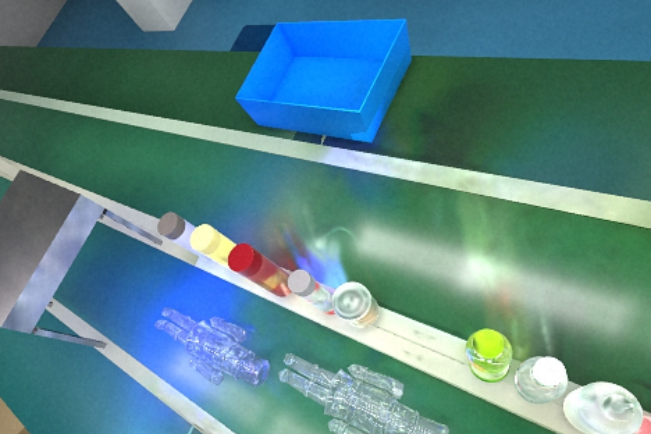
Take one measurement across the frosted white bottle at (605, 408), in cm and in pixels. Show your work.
Real span ≈ 11.1 cm
Edge pixels: (563, 405), (642, 412)
Apparent span = sqrt((642 - 563)^2 + (412 - 405)^2) = 79 px
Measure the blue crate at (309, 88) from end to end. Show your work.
Real span ≈ 41.4 cm
Edge pixels: (256, 61), (400, 83)
Apparent span = sqrt((400 - 256)^2 + (83 - 61)^2) = 146 px
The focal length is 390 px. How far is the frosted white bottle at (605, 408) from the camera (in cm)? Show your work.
Depth = focal length * real span / apparent span = 390 * 11.1 / 79 = 54.8 cm
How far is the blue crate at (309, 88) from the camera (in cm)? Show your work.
Depth = focal length * real span / apparent span = 390 * 41.4 / 146 = 110.6 cm
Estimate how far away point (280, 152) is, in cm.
110.8
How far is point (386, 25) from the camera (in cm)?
96.5
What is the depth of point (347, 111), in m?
0.907
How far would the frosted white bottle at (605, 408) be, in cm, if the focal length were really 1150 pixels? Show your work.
Depth = focal length * real span / apparent span = 1150 * 11.1 / 79 = 161.6 cm
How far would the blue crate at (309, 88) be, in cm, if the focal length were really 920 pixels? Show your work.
Depth = focal length * real span / apparent span = 920 * 41.4 / 146 = 260.9 cm
